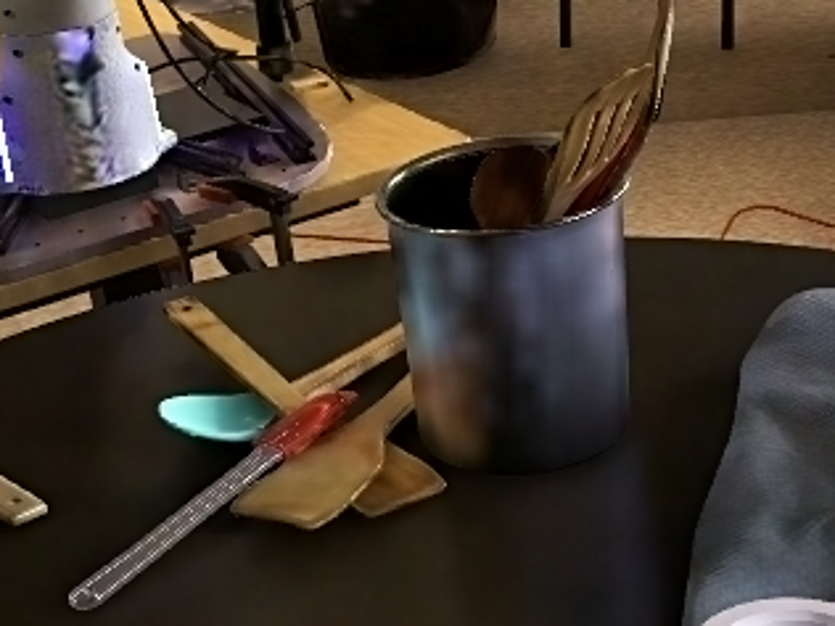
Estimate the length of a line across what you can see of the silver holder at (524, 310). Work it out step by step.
Real span: about 12.8 cm
Opposite edges: (399, 305), (626, 305)
Span in pixels = 626 - 399 = 227 px
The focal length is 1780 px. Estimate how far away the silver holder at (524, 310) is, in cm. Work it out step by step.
Depth = focal length * real span / span in pixels = 1780 * 12.8 / 227 = 100.4 cm
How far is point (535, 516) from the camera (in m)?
0.98
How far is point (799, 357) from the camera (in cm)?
106.5
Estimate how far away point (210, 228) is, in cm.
155.1
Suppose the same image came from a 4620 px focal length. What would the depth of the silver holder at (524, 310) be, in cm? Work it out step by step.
Depth = focal length * real span / span in pixels = 4620 * 12.8 / 227 = 260.5 cm
